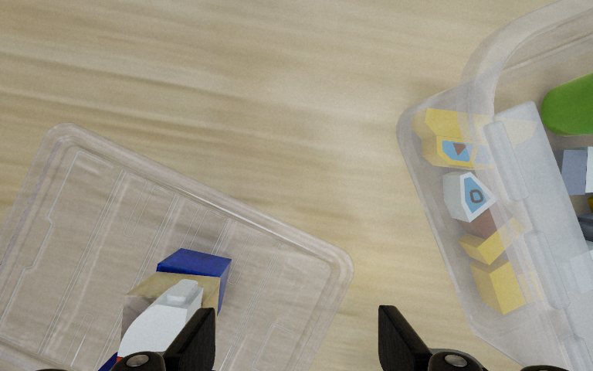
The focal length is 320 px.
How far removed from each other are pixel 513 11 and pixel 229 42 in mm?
268

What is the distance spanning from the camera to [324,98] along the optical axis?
30.0 centimetres

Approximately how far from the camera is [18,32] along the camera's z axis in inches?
11.51

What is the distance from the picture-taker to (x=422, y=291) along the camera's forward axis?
1.011ft

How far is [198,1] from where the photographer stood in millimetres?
295

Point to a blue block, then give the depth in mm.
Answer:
(206, 264), 267 mm

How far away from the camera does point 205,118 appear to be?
0.298 metres

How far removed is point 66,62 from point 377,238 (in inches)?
13.10

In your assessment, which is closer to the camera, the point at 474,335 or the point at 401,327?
the point at 401,327

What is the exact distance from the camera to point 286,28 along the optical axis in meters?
0.297

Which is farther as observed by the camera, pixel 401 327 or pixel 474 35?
pixel 474 35

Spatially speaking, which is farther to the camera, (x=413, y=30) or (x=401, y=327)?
(x=413, y=30)

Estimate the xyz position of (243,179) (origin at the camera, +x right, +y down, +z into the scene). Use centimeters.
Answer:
(-5.0, -0.5, 30.1)

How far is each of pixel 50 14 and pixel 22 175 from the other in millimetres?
150

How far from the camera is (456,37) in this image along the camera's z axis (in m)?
0.301

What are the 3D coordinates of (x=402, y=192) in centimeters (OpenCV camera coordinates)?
(10.1, 0.7, 30.5)

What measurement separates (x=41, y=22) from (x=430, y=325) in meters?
0.461

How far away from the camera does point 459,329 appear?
31.0 cm
